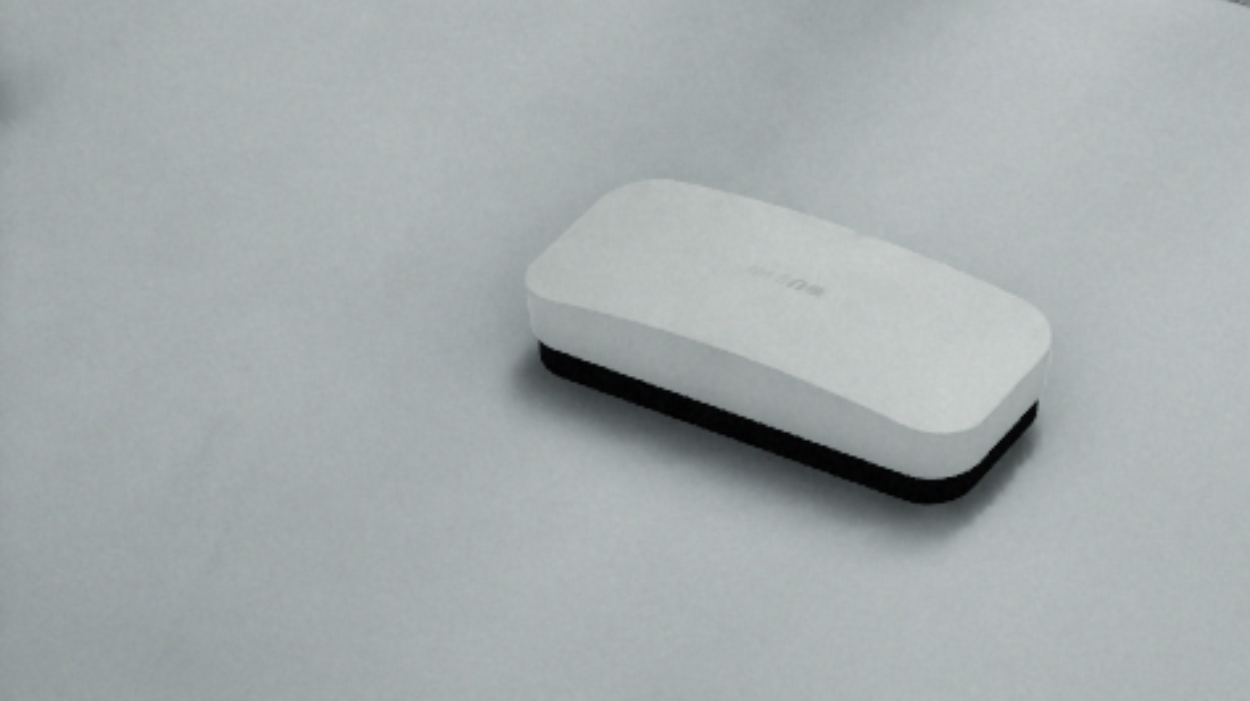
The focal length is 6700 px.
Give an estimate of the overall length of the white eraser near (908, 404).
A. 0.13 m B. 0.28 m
A

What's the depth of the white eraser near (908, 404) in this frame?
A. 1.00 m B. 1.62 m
B

